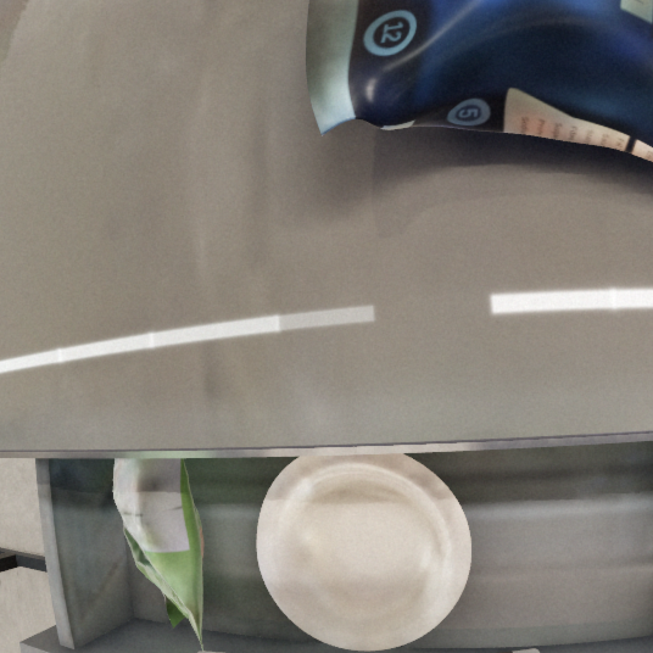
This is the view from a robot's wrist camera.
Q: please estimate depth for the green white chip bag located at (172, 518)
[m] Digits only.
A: 0.312
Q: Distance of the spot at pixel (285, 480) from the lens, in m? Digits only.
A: 0.329
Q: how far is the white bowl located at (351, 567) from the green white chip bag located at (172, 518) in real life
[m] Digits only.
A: 0.142
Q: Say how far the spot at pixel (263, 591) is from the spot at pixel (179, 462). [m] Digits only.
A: 0.141
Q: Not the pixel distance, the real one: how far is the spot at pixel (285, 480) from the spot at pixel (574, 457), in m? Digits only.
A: 0.210
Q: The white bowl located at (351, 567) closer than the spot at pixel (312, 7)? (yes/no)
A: No.
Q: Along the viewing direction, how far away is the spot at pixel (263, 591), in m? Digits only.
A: 0.363
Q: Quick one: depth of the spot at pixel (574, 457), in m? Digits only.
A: 0.317
